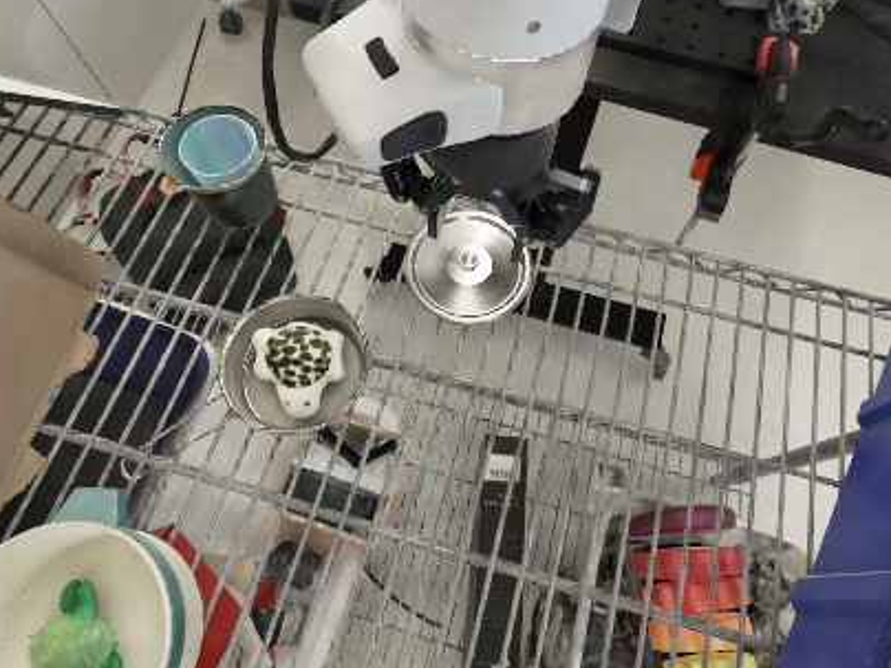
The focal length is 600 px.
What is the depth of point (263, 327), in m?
0.436
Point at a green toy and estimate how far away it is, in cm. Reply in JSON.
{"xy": [78, 629], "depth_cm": 33.4}
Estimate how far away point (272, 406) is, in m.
0.419
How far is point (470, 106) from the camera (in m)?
0.254
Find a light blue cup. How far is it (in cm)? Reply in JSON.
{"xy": [212, 151], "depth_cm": 45.6}
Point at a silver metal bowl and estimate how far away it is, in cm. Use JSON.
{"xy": [234, 358], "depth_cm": 41.8}
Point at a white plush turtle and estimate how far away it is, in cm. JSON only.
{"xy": [312, 360], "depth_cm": 40.7}
